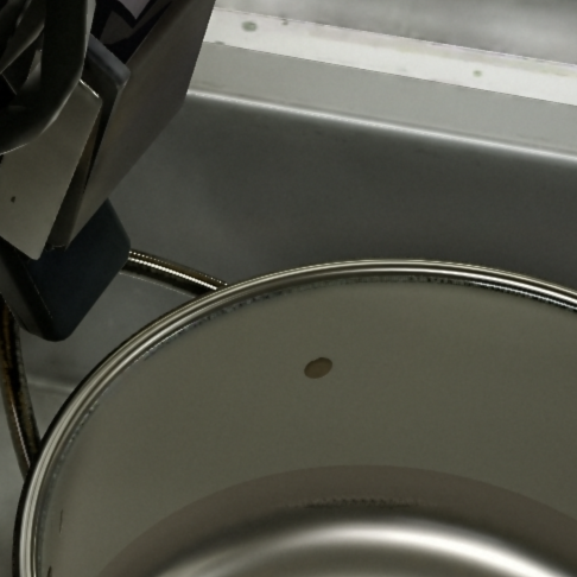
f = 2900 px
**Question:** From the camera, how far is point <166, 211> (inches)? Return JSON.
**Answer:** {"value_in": 19.7}

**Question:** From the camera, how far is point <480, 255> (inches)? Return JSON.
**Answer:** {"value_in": 19.7}

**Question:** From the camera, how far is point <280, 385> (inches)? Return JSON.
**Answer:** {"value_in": 19.0}

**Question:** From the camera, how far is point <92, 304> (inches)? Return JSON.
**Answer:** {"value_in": 17.8}

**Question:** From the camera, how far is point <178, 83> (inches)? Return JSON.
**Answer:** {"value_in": 15.5}

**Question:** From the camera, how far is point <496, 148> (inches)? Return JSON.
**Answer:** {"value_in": 19.2}

